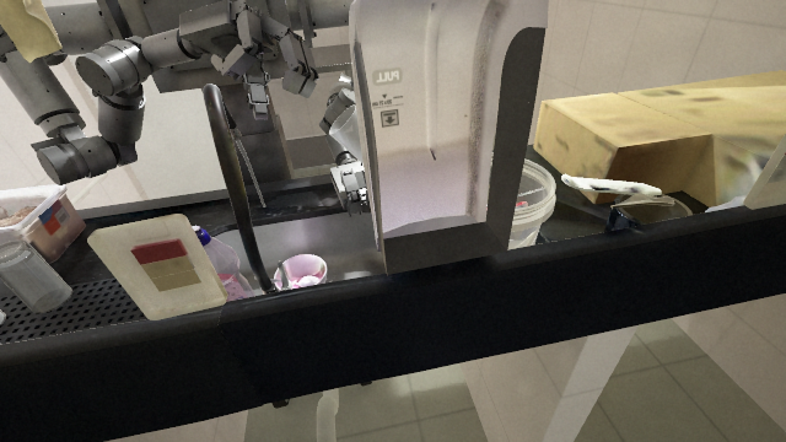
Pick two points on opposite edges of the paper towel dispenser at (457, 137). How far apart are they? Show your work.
True size ≈ 18.1 cm
Opposite edges: (360, 137), (529, 137)
Apparent size = 529 - 360 = 169 px
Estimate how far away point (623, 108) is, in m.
0.850
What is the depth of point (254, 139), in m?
0.914
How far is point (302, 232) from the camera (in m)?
0.890
